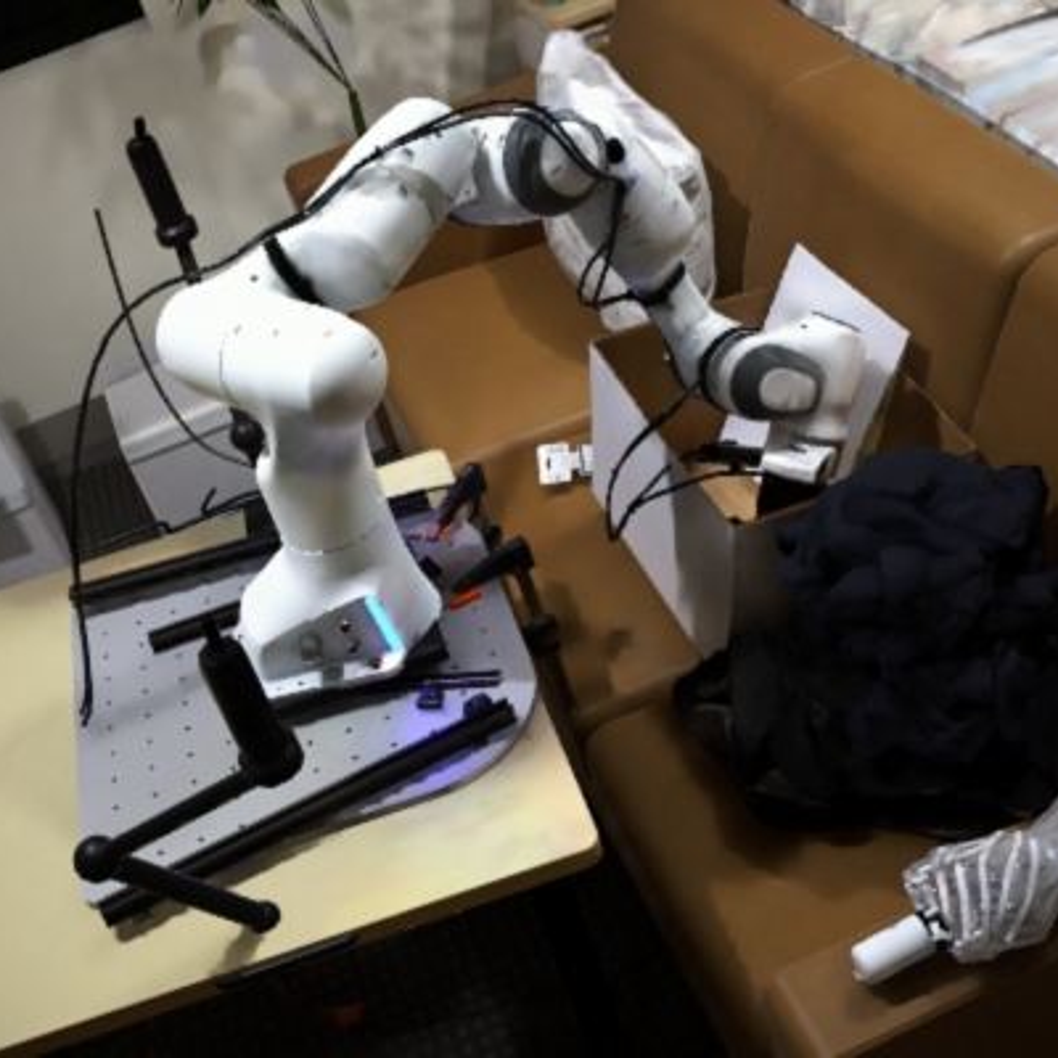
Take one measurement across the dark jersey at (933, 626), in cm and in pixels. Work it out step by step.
Real span ≈ 30.6 cm
Edges: (917, 756), (955, 454)
Apparent span = √((955 − 917)² + (756 − 454)²) = 304 px
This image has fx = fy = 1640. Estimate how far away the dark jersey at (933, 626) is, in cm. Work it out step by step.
Depth = focal length × real span ÷ apparent span = 1640 × 30.6 ÷ 304 = 165.1 cm
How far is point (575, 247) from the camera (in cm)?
253.0
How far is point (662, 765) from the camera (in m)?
1.92
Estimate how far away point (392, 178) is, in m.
1.50
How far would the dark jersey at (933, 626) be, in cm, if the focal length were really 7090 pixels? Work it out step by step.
Depth = focal length × real span ÷ apparent span = 7090 × 30.6 ÷ 304 = 713.7 cm
